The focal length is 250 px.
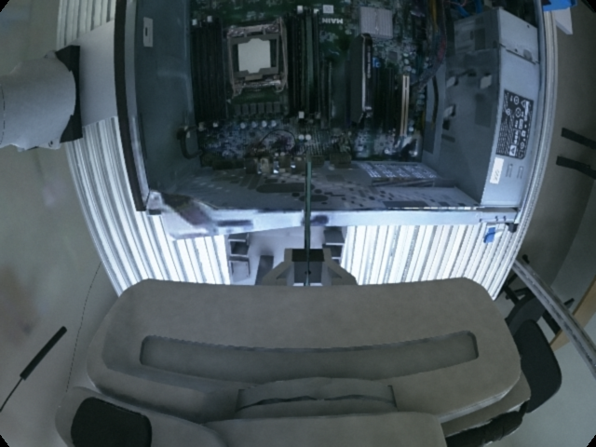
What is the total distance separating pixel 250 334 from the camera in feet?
0.305

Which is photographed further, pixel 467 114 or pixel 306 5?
pixel 306 5

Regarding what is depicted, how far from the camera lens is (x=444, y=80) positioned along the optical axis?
0.820 feet

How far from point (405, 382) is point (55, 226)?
62.76 inches

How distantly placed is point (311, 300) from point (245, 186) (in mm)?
185

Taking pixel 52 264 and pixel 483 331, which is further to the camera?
pixel 52 264

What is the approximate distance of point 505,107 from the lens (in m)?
0.164

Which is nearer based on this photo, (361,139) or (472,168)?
(472,168)

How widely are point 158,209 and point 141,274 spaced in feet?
1.223

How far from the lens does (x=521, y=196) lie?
0.207 m

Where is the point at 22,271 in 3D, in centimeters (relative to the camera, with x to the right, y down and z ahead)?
(-131.1, 22.8, 66.0)

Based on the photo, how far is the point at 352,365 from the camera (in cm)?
8.3

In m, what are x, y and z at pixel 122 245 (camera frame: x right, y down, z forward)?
(-0.373, 0.046, 0.443)

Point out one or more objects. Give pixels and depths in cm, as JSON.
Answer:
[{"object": "silver processor chip", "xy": [255, 50], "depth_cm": 26.0}, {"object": "memory module", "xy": [308, 209], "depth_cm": 14.6}]

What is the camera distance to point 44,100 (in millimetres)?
202

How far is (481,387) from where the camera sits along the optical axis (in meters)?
0.062

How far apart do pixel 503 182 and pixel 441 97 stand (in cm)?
14.2

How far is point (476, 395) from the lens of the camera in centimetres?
6.0
